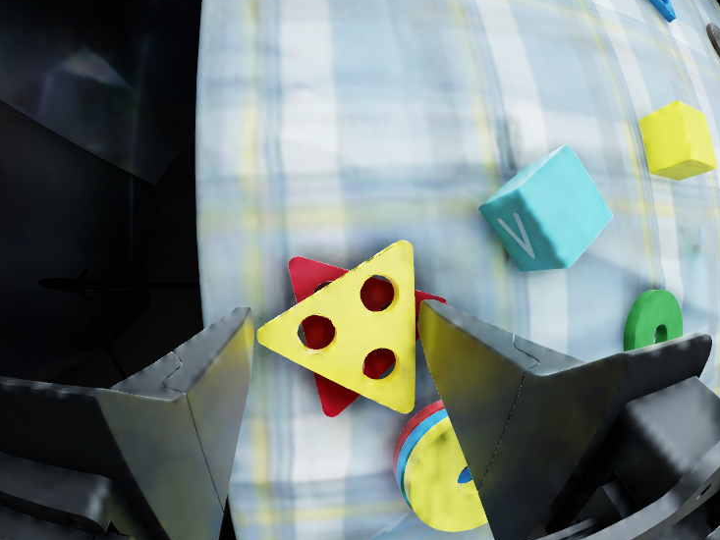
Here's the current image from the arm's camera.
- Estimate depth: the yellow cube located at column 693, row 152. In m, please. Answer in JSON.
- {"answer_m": 0.121}
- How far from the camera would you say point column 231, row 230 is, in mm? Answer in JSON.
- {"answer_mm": 121}
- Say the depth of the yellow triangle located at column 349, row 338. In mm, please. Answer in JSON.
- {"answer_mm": 109}
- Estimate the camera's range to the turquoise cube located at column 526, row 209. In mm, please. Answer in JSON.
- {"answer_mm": 106}
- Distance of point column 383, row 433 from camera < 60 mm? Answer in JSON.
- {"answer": false}
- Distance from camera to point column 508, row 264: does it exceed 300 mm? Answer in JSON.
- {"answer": false}
